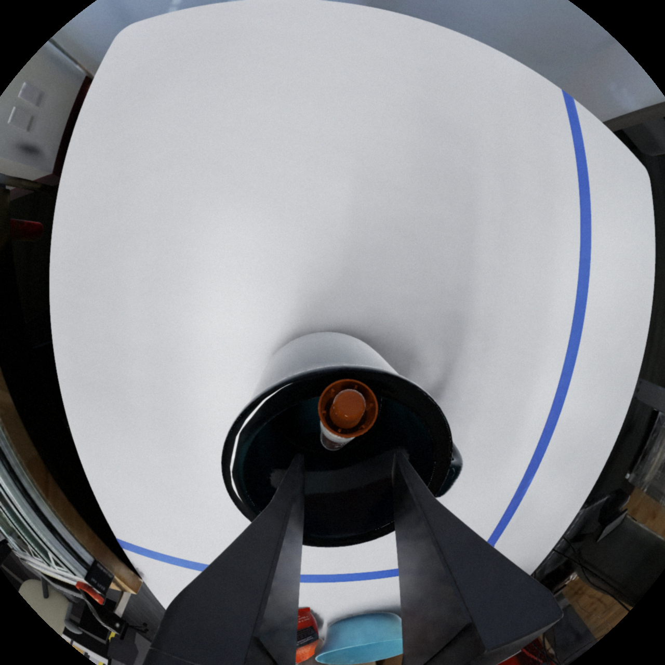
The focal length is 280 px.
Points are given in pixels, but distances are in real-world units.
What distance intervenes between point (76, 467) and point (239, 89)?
46.6 cm

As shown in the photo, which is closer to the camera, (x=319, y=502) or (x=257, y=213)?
(x=319, y=502)

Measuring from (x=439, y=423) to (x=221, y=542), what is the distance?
27.2 cm

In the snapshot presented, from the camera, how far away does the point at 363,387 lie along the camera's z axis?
86mm

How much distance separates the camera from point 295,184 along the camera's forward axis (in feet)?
0.548

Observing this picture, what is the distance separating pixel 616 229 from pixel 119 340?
52.7 centimetres

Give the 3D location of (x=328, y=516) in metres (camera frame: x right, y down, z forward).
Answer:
(-0.002, 0.101, 0.132)

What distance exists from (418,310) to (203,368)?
0.521ft

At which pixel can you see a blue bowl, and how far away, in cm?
(380, 629), 24.5 cm

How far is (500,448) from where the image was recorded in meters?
0.231

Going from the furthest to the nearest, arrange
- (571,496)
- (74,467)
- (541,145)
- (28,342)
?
(571,496), (74,467), (28,342), (541,145)

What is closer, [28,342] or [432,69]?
[432,69]

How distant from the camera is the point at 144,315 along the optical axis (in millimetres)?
173

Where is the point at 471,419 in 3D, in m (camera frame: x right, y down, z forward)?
(0.122, 0.076, 0.218)

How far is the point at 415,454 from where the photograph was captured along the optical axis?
133mm

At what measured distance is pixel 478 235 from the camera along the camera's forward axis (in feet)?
0.609

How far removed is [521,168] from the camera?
0.581 ft

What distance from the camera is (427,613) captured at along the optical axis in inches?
1.79
